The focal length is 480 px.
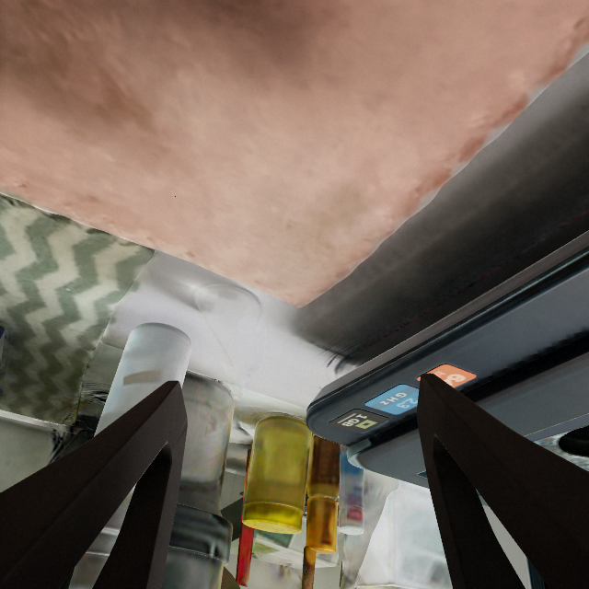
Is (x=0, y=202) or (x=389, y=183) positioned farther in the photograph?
(x=0, y=202)

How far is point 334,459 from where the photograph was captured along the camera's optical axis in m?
0.331

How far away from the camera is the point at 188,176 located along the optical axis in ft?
0.491

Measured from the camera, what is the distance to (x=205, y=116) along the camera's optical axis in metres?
0.131

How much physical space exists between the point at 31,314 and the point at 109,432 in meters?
0.172

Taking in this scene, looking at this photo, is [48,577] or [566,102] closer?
[48,577]

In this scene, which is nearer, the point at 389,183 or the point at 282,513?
the point at 389,183

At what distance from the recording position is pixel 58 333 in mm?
245

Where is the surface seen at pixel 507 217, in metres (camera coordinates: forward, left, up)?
(0.159, -0.070, 0.025)

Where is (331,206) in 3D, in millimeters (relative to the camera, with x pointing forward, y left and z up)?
(154, -12, 28)

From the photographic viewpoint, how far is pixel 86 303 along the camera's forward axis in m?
0.218

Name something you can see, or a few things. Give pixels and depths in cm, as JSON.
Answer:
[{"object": "yellow jar", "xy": [287, 450], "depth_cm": 30.9}]

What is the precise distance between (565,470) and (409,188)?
95mm

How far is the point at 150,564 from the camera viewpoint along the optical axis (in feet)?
0.308

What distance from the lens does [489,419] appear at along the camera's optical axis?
0.283 ft

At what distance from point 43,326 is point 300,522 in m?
0.190

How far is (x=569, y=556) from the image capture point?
0.055 meters

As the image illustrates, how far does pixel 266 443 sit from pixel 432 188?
0.220 metres
